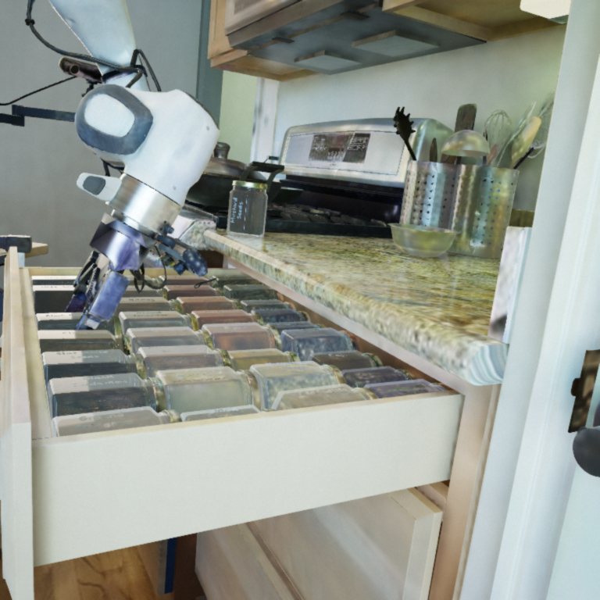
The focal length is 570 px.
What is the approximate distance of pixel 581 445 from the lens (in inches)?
12.45

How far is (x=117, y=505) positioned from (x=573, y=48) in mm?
497

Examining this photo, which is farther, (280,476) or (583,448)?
(280,476)

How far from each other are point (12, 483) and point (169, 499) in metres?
0.122

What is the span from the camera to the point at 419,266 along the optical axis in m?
0.931

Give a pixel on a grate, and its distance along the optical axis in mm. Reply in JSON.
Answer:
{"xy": [342, 226], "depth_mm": 1293}

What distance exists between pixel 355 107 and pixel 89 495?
1.665m

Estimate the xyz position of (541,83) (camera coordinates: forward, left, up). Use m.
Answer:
(1.218, -0.515, 0.462)

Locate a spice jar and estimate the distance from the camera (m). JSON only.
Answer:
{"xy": [251, 221], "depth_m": 1.077}

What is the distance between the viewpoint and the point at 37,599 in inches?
53.46

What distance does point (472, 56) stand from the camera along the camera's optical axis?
1.395m

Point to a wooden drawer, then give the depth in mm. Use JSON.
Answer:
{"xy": [86, 491], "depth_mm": 418}

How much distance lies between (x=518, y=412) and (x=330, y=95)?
67.35 inches

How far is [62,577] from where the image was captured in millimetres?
1435

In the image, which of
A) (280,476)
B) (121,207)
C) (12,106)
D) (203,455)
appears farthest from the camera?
(12,106)

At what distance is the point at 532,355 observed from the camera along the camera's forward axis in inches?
18.92

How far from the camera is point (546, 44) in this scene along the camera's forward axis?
120.5 centimetres

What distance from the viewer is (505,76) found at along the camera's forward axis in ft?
4.281

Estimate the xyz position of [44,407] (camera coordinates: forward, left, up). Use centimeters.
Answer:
(45.5, 20.4, -8.6)

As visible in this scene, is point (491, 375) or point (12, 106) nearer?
point (491, 375)
